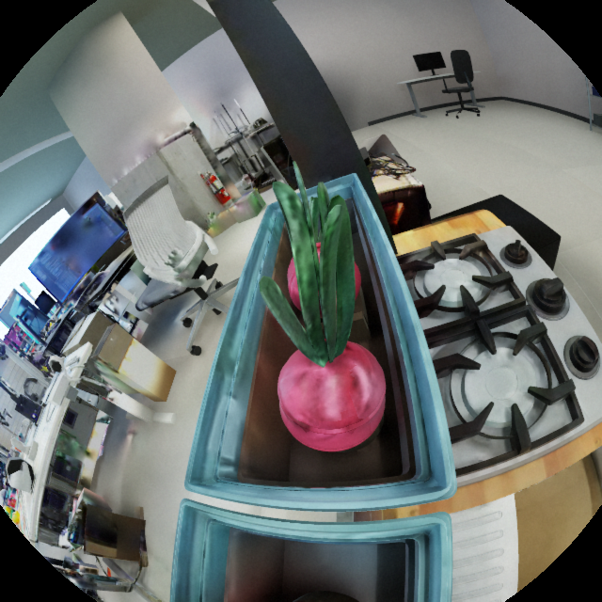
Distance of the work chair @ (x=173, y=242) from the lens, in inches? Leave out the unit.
44.1
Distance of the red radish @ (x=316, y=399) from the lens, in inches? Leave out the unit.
3.4
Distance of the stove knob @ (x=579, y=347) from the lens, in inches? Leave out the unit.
4.9
